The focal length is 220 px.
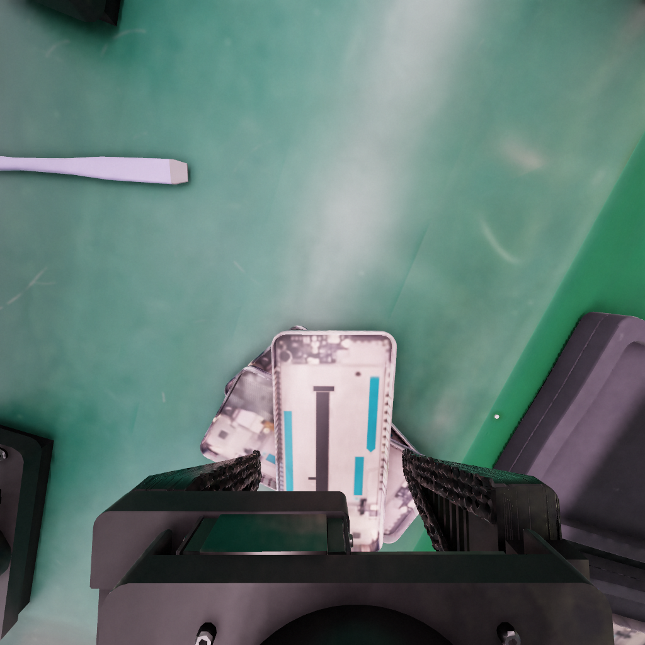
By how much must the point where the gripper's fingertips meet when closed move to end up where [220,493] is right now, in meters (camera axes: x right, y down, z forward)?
(-0.038, -0.038, -0.074)

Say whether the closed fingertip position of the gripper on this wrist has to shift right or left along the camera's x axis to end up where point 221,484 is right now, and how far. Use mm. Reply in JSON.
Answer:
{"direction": "left", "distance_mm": 48}

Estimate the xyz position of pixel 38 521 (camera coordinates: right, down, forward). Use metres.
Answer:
(-0.237, 0.167, 0.185)

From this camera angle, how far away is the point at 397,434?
0.549ft

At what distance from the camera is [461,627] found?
0.044m

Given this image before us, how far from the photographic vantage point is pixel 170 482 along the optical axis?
0.073m

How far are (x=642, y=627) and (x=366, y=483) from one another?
277mm

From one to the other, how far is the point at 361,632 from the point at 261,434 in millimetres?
131

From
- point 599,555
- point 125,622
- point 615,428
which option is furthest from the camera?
point 599,555

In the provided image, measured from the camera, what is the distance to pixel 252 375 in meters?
0.150

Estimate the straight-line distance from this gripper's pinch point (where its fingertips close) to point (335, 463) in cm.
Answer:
1.3

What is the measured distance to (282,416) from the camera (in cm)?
14.7

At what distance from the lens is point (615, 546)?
0.165m

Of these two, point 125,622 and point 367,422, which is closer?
point 125,622

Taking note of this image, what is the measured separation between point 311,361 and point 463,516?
3.89 inches

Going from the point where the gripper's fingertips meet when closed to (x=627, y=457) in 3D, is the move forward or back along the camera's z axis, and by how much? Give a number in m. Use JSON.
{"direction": "forward", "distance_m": 0.019}

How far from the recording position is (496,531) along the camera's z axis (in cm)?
7.1

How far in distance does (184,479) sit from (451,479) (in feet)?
0.333

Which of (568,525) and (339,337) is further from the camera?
(568,525)

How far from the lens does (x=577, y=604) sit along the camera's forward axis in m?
0.044

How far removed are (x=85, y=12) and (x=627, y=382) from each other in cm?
38.4

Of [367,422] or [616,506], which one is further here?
[616,506]

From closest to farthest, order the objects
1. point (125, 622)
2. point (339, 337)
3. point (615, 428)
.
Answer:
point (125, 622) < point (339, 337) < point (615, 428)

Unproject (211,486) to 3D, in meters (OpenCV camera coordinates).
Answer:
(-0.041, 0.062, 0.083)

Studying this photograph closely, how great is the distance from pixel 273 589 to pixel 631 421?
0.834 ft

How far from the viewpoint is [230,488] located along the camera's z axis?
9.8cm

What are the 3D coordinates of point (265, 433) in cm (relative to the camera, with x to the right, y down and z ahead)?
(-4.1, 7.9, 15.8)
